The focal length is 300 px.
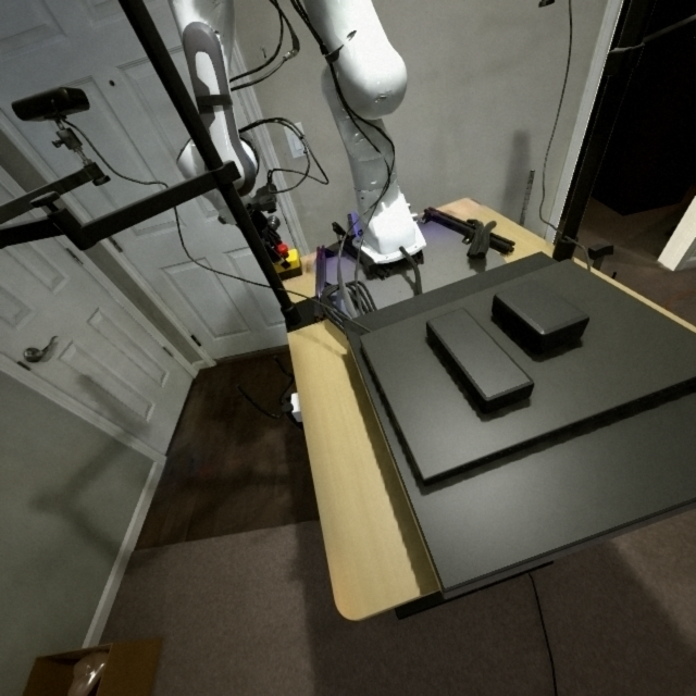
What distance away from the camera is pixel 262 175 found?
144.3cm

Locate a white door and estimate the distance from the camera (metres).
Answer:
(71, 331), 1.479 metres

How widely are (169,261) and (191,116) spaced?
59.20 inches

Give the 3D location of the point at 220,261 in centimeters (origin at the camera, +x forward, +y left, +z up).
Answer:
(174.9, 73.8, 50.0)

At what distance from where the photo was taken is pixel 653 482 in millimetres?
312

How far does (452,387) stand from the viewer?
41.1 centimetres

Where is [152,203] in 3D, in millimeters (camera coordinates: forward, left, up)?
(479, 309, 228)

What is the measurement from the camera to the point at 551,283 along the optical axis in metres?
0.50

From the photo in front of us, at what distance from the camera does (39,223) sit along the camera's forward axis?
1.426 ft

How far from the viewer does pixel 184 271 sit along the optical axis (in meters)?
1.78

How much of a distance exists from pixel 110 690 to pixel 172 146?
2.08 metres

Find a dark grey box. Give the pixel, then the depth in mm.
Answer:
(522, 307), 418 mm

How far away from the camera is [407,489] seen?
1.190ft

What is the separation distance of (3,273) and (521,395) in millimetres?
1895

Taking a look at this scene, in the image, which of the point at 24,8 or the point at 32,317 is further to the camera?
the point at 32,317

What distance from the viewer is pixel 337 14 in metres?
0.52

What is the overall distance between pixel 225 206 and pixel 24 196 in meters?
0.35

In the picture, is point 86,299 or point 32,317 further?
point 86,299

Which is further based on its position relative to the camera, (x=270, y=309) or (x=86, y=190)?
(x=270, y=309)
